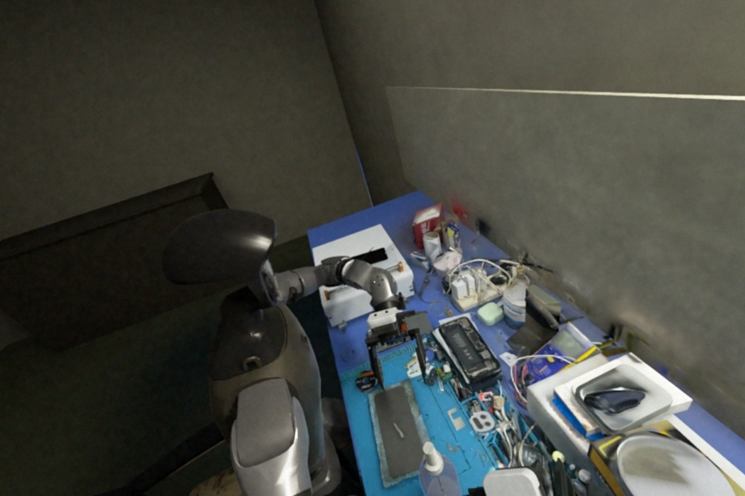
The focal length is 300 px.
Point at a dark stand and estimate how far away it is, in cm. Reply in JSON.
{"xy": [538, 300], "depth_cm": 59.5}
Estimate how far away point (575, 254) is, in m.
0.68
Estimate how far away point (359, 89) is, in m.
1.98
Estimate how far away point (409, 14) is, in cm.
101.7
